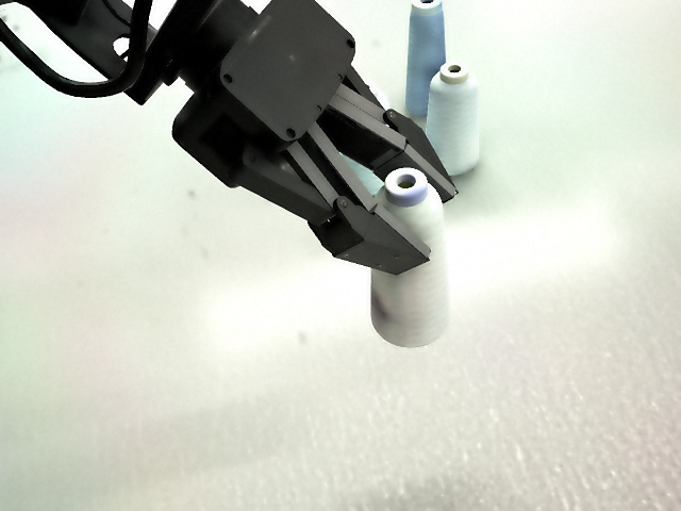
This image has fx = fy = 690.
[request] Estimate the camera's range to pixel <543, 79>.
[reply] Approximately 71.5 centimeters.
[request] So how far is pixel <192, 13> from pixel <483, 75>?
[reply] Close to 50.5 centimeters.
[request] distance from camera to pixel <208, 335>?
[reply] The camera is 54.6 centimeters from pixel <208, 335>.
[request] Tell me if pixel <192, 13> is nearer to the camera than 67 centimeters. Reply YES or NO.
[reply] YES.
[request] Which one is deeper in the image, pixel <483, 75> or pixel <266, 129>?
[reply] It would be pixel <483, 75>.
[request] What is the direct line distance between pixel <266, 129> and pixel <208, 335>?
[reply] The distance is about 29.3 centimeters.
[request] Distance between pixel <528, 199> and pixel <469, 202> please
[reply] Estimated: 5.1 centimeters.
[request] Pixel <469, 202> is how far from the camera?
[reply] Somewhere near 61.2 centimeters.
